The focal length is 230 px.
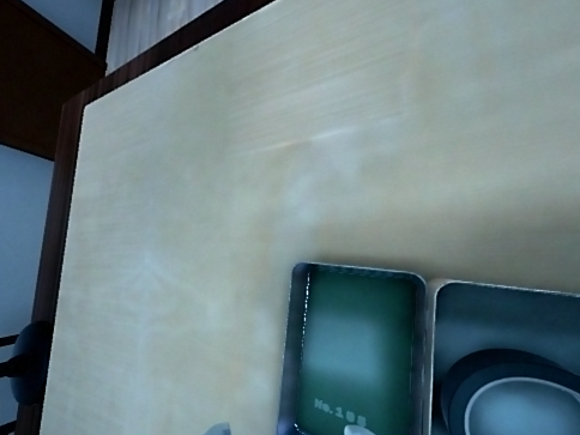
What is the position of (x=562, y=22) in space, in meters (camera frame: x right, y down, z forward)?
(0.147, -0.104, 0.140)

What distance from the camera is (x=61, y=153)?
409 mm

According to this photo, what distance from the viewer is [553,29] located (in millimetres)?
141

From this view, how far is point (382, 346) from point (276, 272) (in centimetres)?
8.5

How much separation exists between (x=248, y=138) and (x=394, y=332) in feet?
0.62

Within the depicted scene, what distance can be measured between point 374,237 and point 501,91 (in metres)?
0.11

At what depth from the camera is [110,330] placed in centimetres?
23.4

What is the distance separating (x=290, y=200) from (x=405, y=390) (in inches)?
5.52

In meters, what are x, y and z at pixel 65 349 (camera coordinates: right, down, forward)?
(-0.282, 0.167, 0.260)

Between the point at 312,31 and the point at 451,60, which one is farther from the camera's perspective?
the point at 312,31

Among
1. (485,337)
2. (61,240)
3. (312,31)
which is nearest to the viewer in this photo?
(485,337)

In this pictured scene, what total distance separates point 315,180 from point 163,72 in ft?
0.83

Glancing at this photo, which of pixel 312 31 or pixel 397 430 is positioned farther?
pixel 312 31

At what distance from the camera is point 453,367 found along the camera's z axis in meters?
0.11

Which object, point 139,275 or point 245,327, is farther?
point 139,275

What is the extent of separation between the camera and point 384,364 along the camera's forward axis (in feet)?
0.42

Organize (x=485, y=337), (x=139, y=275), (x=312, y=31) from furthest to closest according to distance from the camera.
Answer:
(x=139, y=275) → (x=312, y=31) → (x=485, y=337)

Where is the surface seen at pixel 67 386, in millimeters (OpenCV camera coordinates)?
(-266, 204, 244)

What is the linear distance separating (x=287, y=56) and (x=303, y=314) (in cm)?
21.6

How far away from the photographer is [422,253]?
5.44 inches

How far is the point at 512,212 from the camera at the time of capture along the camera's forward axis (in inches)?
4.99

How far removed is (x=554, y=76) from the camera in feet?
0.44

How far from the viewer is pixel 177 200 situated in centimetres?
23.3
